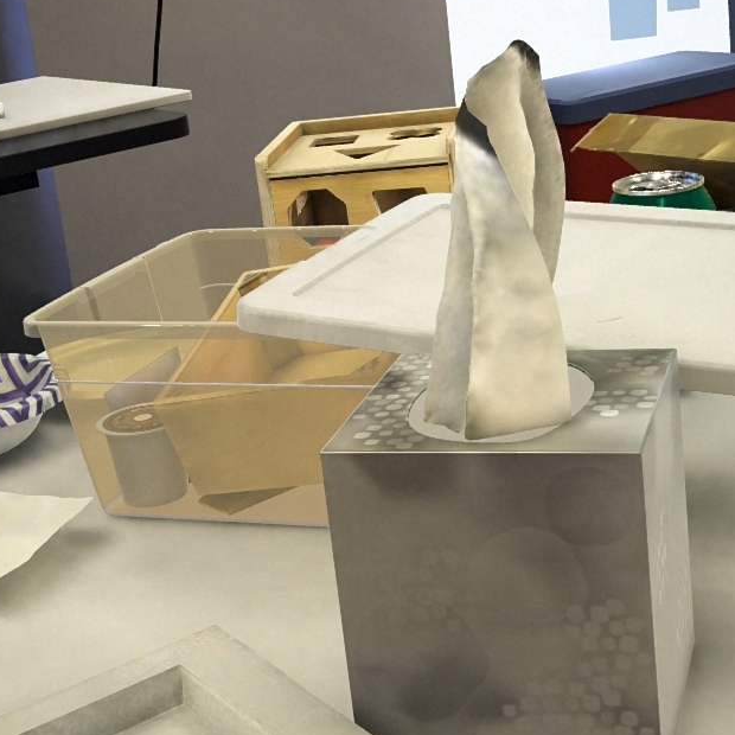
The straight-line distance between the gray tissue box at (x=470, y=557) and the surface at (x=259, y=315) is 0.241 metres.
The gray tissue box at (x=470, y=557) has a depth from the camera of 0.554 metres.
The surface at (x=43, y=370) appears at a camera distance of 1.028 metres.
